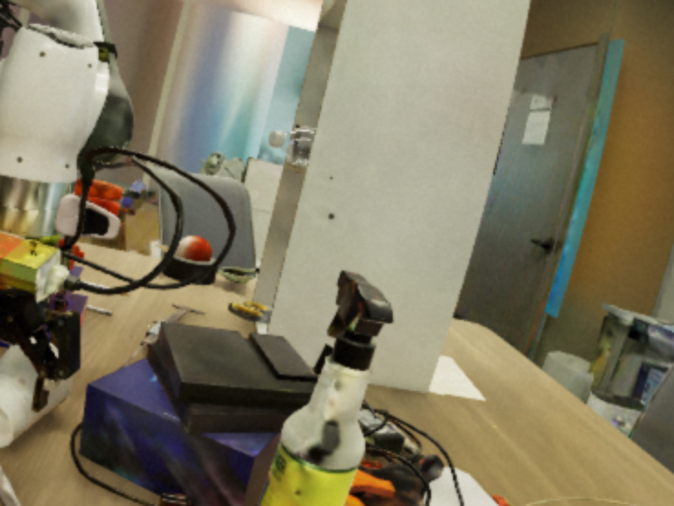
(1) What distance separates the black box seen at column 205, row 357 from the camera? Roughly is fine.
Solution: Around 54cm.
(2) Estimate depth: the blue box seen at column 145, row 415. Roughly is fine.
Solution: Around 48cm.
(3) Based on this photo, what's the distance between the point at column 426, row 327 and the black box seen at column 205, row 357? Roughly is fine.
Solution: Around 48cm.
